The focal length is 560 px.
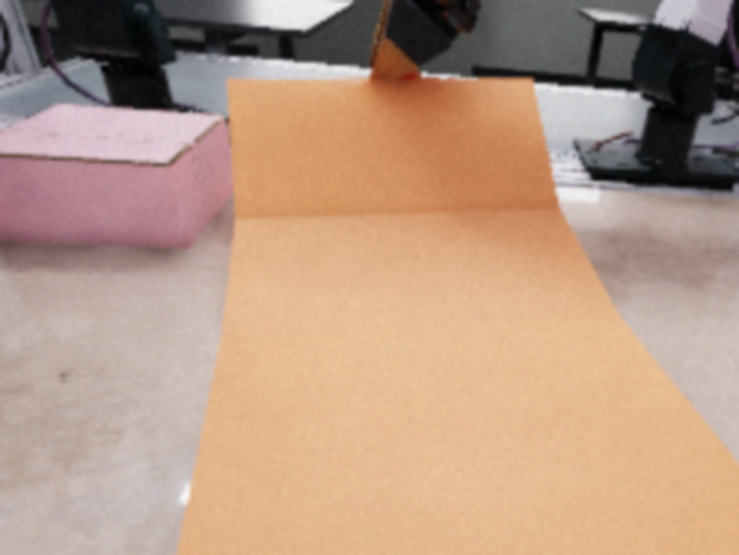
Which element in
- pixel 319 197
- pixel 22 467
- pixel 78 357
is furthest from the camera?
pixel 319 197

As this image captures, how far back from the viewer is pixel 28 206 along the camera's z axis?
507 millimetres

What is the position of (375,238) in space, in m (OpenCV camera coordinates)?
(0.018, -0.025, 0.478)

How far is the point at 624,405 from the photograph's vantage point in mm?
307

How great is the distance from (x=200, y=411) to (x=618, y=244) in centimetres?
38.7

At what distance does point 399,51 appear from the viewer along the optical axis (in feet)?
1.688

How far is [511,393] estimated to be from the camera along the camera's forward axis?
32.5 cm

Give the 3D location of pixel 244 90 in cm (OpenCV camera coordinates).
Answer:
(-8.9, -15.3, 55.7)

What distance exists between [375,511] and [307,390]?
3.91 inches

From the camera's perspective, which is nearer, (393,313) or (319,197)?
(393,313)

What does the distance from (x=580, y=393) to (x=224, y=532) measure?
0.680 feet

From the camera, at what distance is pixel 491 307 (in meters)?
0.407

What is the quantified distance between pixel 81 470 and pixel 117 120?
0.360m

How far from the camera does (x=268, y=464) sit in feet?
0.951

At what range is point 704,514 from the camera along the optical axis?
23.3 cm

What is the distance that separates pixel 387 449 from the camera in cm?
29.2
